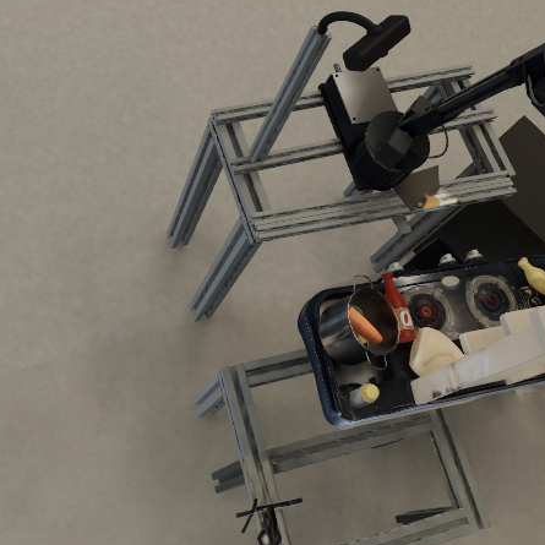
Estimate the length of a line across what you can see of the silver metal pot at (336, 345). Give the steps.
Actual size ≈ 11.2 cm
Edge pixels: (335, 359), (389, 301)
Size in the image = √((389 − 335)² + (359 − 301)²) = 79 px
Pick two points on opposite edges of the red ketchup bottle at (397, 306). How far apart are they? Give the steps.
Actual size ≈ 10.3 cm
Edge pixels: (387, 273), (409, 341)
Size in the image = √((409 − 387)² + (341 − 273)²) = 71 px
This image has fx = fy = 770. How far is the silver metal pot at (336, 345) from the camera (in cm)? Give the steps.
Distance = focal length × actual size / size in the image = 770 × 11.2 / 79 = 109.2 cm
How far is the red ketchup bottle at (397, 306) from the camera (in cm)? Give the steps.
Distance = focal length × actual size / size in the image = 770 × 10.3 / 71 = 111.7 cm
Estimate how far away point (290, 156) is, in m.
1.178
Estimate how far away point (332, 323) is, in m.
1.043
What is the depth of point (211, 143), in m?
1.244
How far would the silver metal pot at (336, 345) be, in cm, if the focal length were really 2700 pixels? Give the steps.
Distance = focal length × actual size / size in the image = 2700 × 11.2 / 79 = 382.8 cm
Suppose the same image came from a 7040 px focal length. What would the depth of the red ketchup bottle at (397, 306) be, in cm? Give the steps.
Distance = focal length × actual size / size in the image = 7040 × 10.3 / 71 = 1021.3 cm
